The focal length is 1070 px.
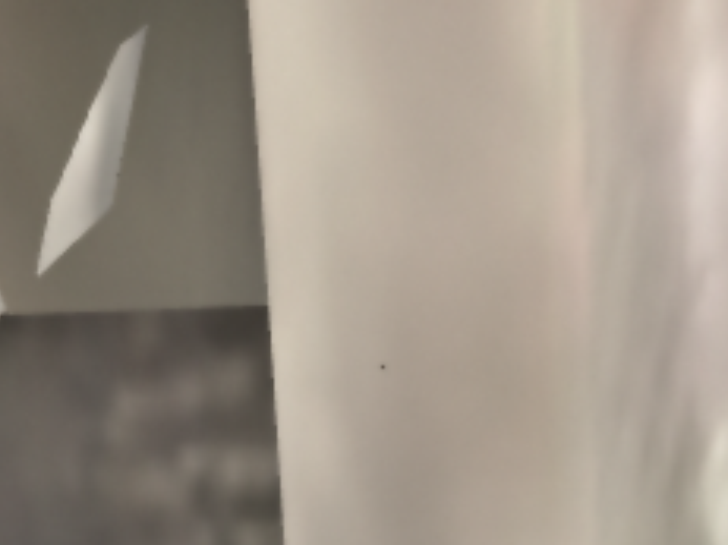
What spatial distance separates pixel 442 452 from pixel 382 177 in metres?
0.034

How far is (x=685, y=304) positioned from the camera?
121mm

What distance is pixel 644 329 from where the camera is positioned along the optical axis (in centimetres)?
12.3

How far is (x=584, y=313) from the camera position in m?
0.123

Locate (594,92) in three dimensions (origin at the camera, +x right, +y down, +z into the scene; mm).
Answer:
(26, -20, 117)

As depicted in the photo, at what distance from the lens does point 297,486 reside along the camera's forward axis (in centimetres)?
13.1

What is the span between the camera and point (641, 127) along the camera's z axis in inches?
4.62

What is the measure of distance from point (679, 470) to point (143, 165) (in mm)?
74

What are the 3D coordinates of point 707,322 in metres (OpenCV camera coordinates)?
(0.040, 0.006, 0.122)

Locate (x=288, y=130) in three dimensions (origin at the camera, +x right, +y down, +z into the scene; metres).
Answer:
(-0.008, -0.016, 0.121)

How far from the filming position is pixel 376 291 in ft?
0.408

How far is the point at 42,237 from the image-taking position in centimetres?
13.4

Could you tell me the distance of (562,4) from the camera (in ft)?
0.378

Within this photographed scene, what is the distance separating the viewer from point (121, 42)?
12.6cm

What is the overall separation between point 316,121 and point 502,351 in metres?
0.034

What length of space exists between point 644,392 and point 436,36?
4.8 centimetres
